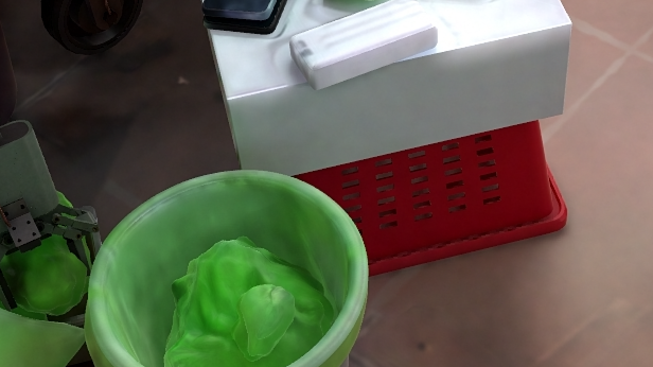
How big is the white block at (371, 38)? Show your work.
Real span ≈ 14.0 cm
Endpoints: (296, 66), (430, 17)
Apparent span = √((430 − 296)² + (66 − 17)²) = 143 px
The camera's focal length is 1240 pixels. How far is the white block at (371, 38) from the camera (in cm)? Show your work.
Distance = focal length × real span ÷ apparent span = 1240 × 14.0 ÷ 143 = 121.4 cm
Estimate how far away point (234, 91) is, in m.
1.228
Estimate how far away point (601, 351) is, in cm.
139.0
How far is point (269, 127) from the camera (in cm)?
126.3
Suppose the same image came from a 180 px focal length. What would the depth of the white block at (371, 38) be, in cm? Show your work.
Distance = focal length × real span ÷ apparent span = 180 × 14.0 ÷ 143 = 17.6 cm
